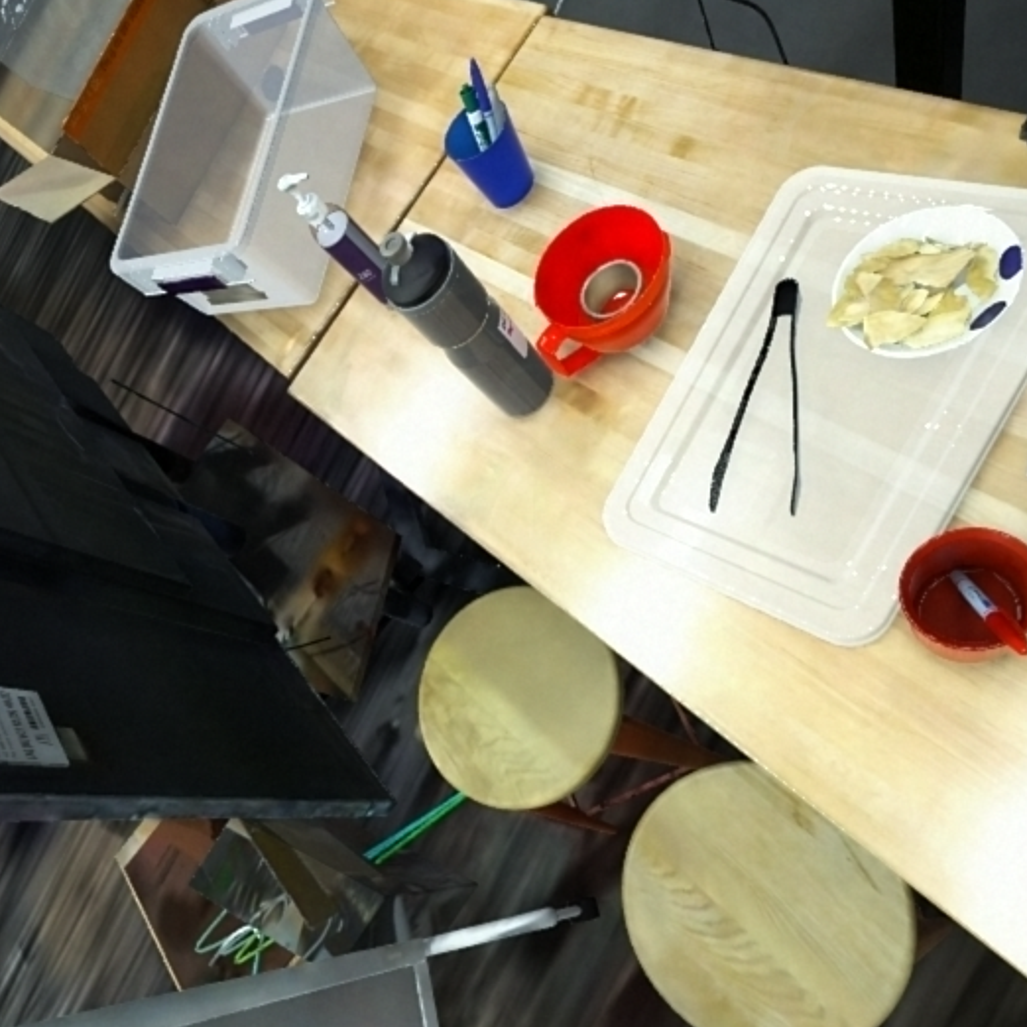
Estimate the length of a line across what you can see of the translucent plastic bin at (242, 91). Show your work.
Actual size ≈ 30.0 cm
Opposite edges: (159, 108), (353, 171)
Apparent size = √((353 − 159)² + (171 − 108)²) = 204 px
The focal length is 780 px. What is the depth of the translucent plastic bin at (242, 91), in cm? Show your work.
Distance = focal length × actual size / apparent size = 780 × 30.0 / 204 = 114.7 cm
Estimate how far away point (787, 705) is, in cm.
65.7
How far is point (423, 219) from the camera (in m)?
1.03
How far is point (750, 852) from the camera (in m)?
0.94
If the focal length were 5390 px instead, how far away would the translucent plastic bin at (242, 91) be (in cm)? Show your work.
Distance = focal length × actual size / apparent size = 5390 × 30.0 / 204 = 792.6 cm
